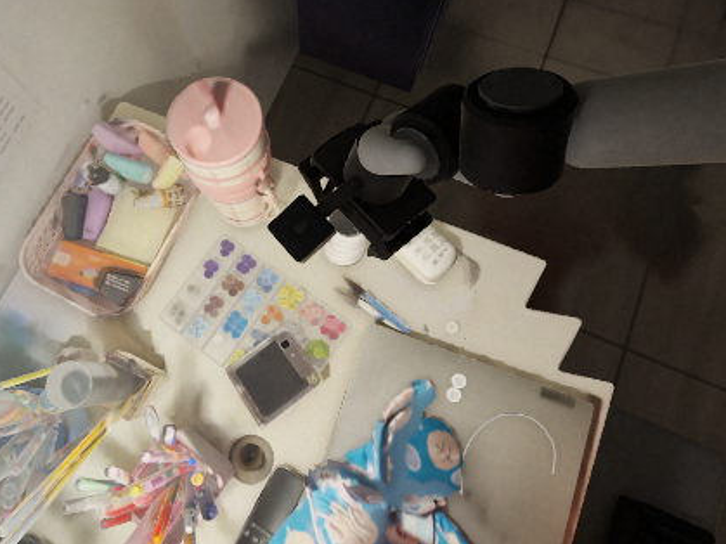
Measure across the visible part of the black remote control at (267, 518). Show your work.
Actual size ≈ 3.4 cm
Edge pixels: (251, 510), (280, 525)
Apparent size = √((280 - 251)² + (525 - 510)²) = 33 px
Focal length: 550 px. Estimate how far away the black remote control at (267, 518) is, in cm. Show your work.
Distance = focal length · actual size / apparent size = 550 · 3.4 / 33 = 56.7 cm
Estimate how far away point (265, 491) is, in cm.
58.8
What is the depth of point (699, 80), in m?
0.301
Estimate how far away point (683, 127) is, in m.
0.301
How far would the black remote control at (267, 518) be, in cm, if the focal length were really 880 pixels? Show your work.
Distance = focal length · actual size / apparent size = 880 · 3.4 / 33 = 90.7 cm
